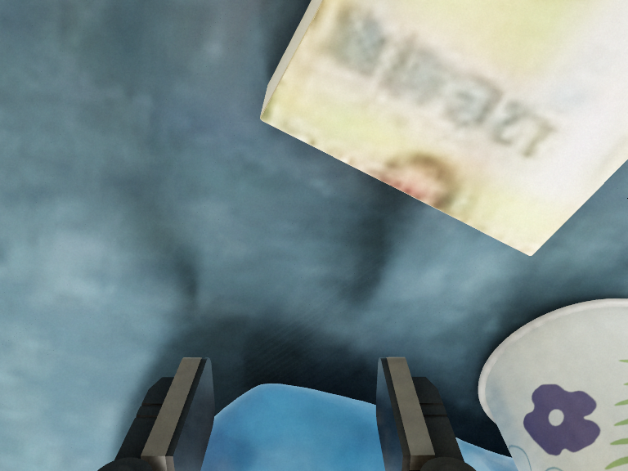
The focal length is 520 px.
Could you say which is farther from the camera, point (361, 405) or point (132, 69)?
point (361, 405)

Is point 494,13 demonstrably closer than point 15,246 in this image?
Yes

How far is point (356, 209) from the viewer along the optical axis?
0.143 meters

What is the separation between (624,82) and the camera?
0.102 metres

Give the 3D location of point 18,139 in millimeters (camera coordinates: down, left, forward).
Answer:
(-24, 74, 130)

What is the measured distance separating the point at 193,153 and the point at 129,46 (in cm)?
2.9

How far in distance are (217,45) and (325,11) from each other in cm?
3.4

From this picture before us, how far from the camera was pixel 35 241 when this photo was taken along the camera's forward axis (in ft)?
0.484

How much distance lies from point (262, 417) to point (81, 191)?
0.080m

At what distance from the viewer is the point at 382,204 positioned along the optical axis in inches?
5.60

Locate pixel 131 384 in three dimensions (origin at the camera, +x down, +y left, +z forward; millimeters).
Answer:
(52, 64, 183)

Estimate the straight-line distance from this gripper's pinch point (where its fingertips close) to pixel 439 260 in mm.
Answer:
57

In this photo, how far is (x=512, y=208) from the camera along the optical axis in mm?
118

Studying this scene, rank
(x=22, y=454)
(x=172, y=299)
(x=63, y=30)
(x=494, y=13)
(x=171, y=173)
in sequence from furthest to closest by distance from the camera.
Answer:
(x=22, y=454) > (x=172, y=299) > (x=171, y=173) > (x=63, y=30) > (x=494, y=13)

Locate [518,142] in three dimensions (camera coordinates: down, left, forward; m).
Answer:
(-0.019, -0.043, 0.109)

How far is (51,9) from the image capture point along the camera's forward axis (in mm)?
113

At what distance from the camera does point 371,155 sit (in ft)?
0.361

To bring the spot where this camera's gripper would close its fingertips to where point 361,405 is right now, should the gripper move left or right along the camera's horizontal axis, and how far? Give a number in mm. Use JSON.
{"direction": "right", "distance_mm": 21}

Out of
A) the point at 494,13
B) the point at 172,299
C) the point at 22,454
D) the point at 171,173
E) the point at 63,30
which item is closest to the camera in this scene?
the point at 494,13

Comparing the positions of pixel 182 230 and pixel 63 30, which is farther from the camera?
pixel 182 230

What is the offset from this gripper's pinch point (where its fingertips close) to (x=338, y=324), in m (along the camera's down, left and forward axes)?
(-0.014, -0.013, 0.028)

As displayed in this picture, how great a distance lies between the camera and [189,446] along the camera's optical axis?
0.119m

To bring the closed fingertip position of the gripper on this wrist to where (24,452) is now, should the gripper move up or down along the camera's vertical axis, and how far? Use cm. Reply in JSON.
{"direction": "down", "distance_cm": 4.3}

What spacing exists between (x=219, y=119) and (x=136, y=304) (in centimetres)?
6.8

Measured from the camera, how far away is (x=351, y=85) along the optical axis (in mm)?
101

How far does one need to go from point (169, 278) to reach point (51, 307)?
0.040 m

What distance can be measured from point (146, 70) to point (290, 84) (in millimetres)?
40
